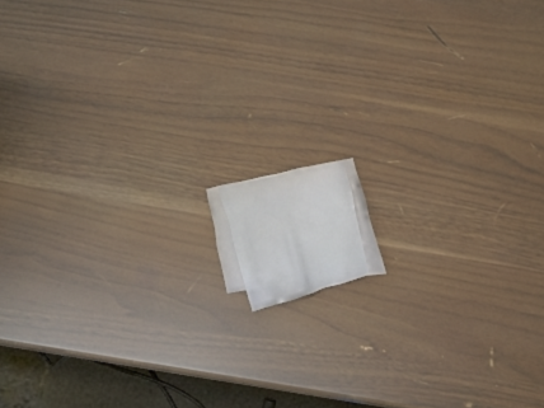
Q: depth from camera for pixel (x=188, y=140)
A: About 547 mm.
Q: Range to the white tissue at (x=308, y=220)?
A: About 523 mm.
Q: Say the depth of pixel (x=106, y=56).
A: About 569 mm.
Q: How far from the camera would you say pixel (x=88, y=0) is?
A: About 583 mm.
